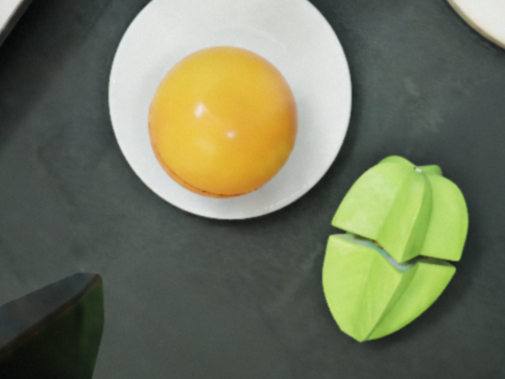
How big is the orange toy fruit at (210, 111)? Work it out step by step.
Physical size ≈ 5.4 cm
Edges: (157, 85), (291, 152)
Size in pixels = sqrt((291 - 157)^2 + (152 - 85)^2) = 150 px
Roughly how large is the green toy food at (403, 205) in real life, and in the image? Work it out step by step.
Physical size ≈ 4.8 cm
Edges: (357, 179), (465, 240)
Size in pixels = sqrt((465 - 357)^2 + (240 - 179)^2) = 124 px
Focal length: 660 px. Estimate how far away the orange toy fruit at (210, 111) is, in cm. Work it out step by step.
Distance from the camera = focal length * physical size / size in pixels = 660 * 5.4 / 150 = 23.8 cm
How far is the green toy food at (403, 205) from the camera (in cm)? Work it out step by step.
Distance from the camera = focal length * physical size / size in pixels = 660 * 4.8 / 124 = 25.5 cm
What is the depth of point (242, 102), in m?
0.228
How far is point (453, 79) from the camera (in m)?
0.274
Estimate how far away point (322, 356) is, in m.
0.300
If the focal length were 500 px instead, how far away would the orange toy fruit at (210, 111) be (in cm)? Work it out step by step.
Distance from the camera = focal length * physical size / size in pixels = 500 * 5.4 / 150 = 18.0 cm
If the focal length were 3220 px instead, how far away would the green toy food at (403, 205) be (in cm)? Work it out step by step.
Distance from the camera = focal length * physical size / size in pixels = 3220 * 4.8 / 124 = 124.6 cm
